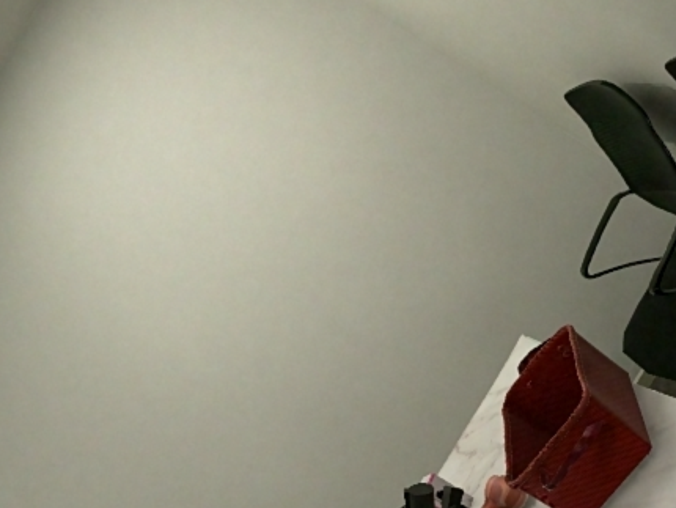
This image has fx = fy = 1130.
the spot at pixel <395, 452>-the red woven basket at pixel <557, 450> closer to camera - the red woven basket at pixel <557, 450>
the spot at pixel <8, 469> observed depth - 3.86 meters
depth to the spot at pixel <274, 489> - 3.98 meters
